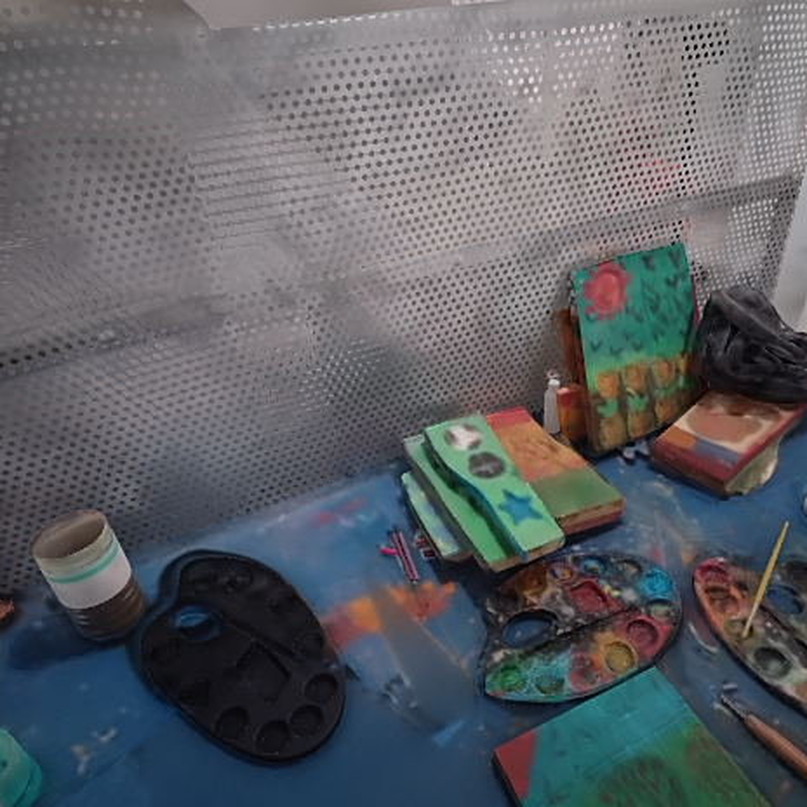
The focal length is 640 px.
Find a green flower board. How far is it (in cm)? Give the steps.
Position in the image: (642, 357)
Edges: (624, 255), (649, 433)
Size in the image = √((649 - 624)² + (433 - 255)²) = 180 px
True size ≈ 22.9 cm
Distance from the camera = focal length · true size / size in the image = 640 · 22.9 / 180 = 81.4 cm
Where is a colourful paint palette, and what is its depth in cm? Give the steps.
Position in the image: (595, 646)
Edges: (497, 626), (677, 626)
Size in the image = 677 - 497 = 180 px
True size ≈ 16.9 cm
Distance from the camera = focal length · true size / size in the image = 640 · 16.9 / 180 = 60.1 cm
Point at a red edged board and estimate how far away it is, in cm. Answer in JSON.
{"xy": [734, 430], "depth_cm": 79.3}
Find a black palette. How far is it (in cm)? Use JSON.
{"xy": [249, 687], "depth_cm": 56.7}
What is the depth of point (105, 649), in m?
0.615
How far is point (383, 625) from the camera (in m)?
0.625
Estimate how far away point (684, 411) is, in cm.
85.6
